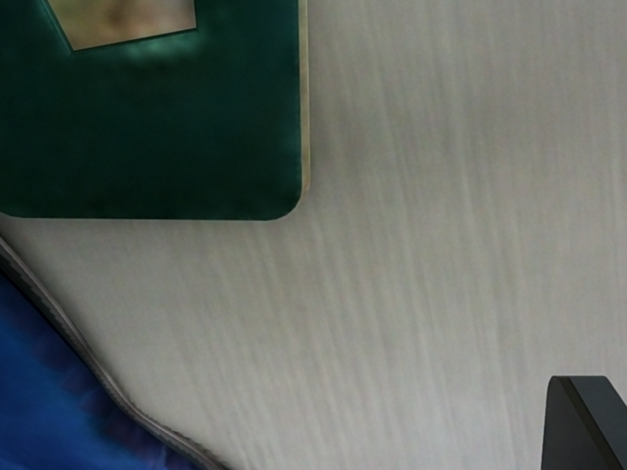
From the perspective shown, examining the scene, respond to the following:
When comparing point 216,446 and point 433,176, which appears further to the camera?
point 216,446

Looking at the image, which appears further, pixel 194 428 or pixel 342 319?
pixel 194 428

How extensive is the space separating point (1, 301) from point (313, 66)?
0.326 feet

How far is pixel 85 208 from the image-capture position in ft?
0.58

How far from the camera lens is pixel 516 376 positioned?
239mm

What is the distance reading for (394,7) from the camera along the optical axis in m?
0.19

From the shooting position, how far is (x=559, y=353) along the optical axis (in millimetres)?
235

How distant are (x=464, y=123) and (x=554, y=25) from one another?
0.03 meters

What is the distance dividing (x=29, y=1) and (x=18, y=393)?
11.2 cm

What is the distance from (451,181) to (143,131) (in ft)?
0.26

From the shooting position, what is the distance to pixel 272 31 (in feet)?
0.52

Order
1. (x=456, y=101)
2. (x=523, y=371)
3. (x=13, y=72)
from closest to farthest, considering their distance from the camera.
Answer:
1. (x=13, y=72)
2. (x=456, y=101)
3. (x=523, y=371)

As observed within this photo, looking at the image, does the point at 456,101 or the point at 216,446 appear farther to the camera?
the point at 216,446

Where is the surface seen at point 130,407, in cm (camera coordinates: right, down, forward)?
(-5.4, 5.0, 24.3)

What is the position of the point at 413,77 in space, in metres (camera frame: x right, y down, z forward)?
(0.024, -0.037, 0.194)

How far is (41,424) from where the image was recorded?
0.755 feet

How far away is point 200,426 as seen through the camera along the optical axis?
25.1 centimetres

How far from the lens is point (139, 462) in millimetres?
243

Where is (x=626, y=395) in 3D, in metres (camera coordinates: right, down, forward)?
(0.093, 0.048, 0.243)

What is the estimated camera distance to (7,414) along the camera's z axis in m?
0.23

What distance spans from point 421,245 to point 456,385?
0.163 feet

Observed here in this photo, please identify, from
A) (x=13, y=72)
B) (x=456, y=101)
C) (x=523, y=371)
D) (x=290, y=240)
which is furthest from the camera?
(x=523, y=371)
